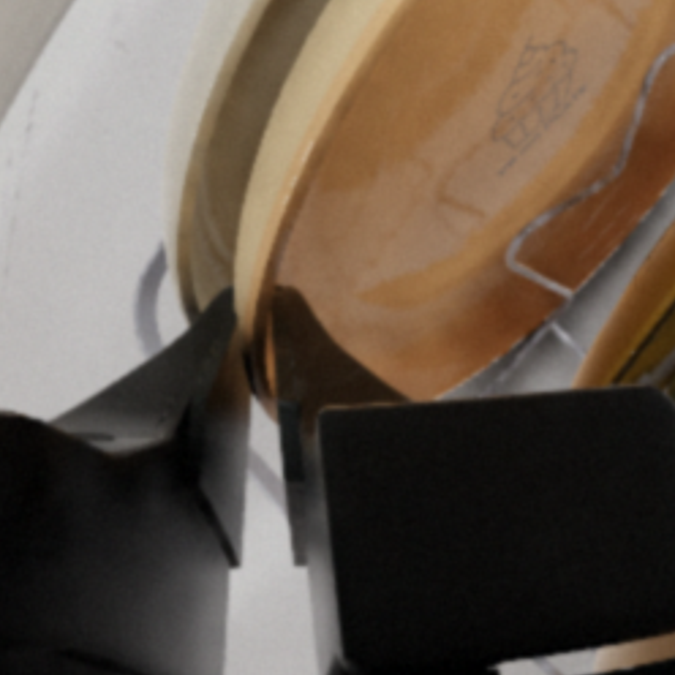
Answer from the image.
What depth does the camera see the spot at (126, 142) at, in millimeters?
The depth of the spot at (126, 142) is 382 mm.
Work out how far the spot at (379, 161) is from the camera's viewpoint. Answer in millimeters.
Measured from the camera, the spot at (379, 161) is 142 mm away.
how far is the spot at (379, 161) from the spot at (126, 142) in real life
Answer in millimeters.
The real-world distance between the spot at (126, 142) and the spot at (379, 161) is approximately 283 mm.
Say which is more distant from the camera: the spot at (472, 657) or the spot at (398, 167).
For the spot at (472, 657) versus the spot at (398, 167), the deeper object is the spot at (398, 167).
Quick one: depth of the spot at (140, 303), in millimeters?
The spot at (140, 303) lies at roughly 223 mm from the camera.
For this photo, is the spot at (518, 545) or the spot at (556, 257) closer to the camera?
Of the spot at (518, 545) and the spot at (556, 257), the shallower in depth is the spot at (518, 545).
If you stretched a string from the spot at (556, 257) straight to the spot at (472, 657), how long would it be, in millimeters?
The spot at (556, 257) and the spot at (472, 657) are 234 mm apart.
